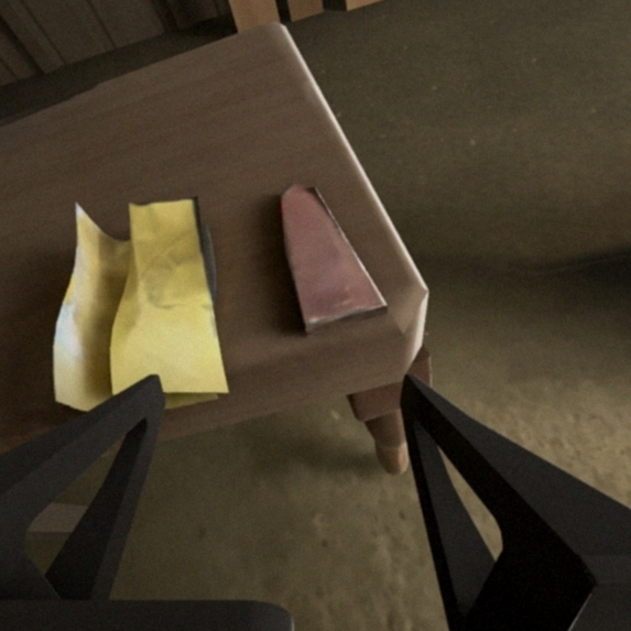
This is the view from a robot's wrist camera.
* **the small pink sanding block at (x=322, y=240) camera depth:** 18.6 centimetres
* **farther object (the spot at (x=4, y=283) | the spot at (x=105, y=170)):** the spot at (x=105, y=170)
* **sensor-to-spot at (x=373, y=207) distance:** 20.6 centimetres
* **d_depth(the spot at (x=240, y=535), the spot at (x=72, y=128)):** 21.3 centimetres
* **sensor-to-spot at (x=58, y=526) distance:** 45.6 centimetres
* **depth at the spot at (x=198, y=351):** 16.7 centimetres
* **real distance the small pink sanding block at (x=322, y=240) to the spot at (x=58, y=526):** 52.4 centimetres
* **d(the spot at (x=72, y=128), the spot at (x=240, y=535)):** 56.8 centimetres
